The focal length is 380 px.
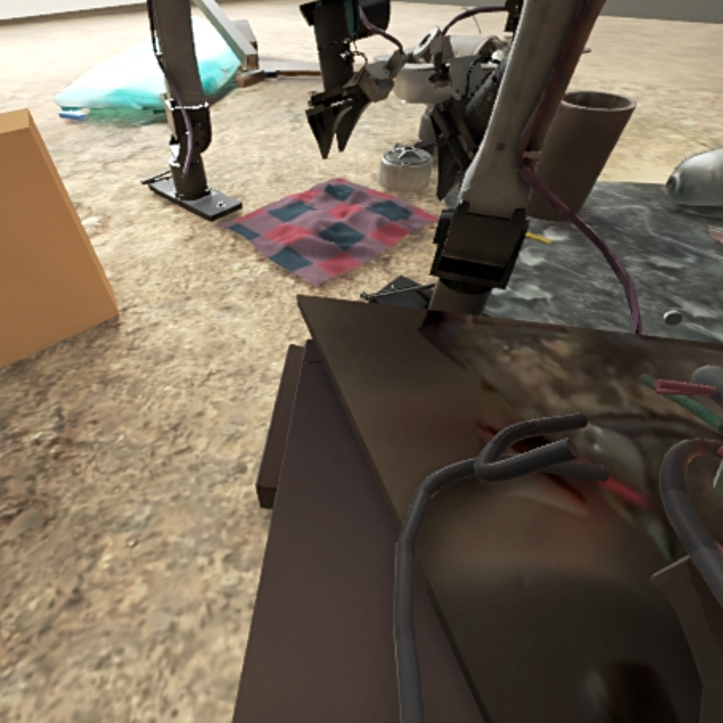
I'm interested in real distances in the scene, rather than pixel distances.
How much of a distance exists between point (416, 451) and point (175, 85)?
693mm

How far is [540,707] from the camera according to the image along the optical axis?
150 mm

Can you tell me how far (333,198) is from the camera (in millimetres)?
775

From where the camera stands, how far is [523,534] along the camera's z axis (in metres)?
0.203

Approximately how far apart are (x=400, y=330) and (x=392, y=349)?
0.91 inches

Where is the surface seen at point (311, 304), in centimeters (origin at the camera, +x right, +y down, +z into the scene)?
(-4.7, -4.0, 32.6)

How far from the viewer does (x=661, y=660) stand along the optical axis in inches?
6.69

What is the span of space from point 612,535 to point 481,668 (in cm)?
9.9

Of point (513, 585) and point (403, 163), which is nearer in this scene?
point (513, 585)

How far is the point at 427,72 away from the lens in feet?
2.888

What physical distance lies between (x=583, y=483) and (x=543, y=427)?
4.1 cm

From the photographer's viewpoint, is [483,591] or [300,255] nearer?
[483,591]

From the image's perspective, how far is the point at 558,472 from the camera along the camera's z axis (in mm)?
225

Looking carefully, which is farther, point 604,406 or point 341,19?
point 341,19

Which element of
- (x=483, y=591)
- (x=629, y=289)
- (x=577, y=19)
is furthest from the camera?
(x=629, y=289)

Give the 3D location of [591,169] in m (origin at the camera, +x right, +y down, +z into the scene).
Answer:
(0.342, -0.280, 0.712)

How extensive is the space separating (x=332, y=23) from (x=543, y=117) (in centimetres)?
52.0

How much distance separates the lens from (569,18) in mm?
312

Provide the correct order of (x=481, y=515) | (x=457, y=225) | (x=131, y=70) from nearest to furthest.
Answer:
(x=481, y=515), (x=457, y=225), (x=131, y=70)

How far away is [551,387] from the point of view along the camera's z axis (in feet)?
0.923

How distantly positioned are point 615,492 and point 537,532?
0.055m

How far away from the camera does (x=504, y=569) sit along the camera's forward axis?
0.188 meters

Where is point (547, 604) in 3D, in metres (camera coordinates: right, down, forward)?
(0.083, 0.116, 0.179)
